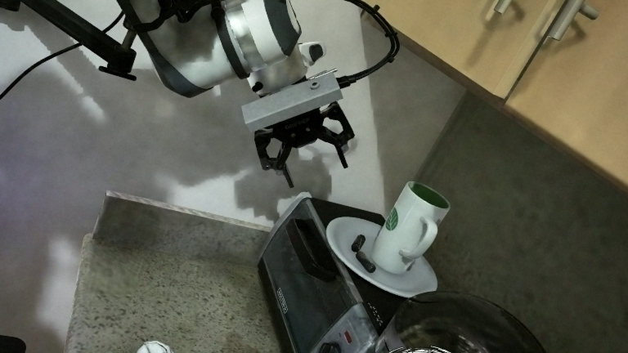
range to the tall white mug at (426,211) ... 856 mm
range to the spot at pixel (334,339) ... 794 mm
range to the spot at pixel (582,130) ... 449 mm
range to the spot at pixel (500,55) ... 557 mm
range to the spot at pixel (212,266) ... 1074 mm
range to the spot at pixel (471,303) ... 698 mm
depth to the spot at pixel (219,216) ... 1054 mm
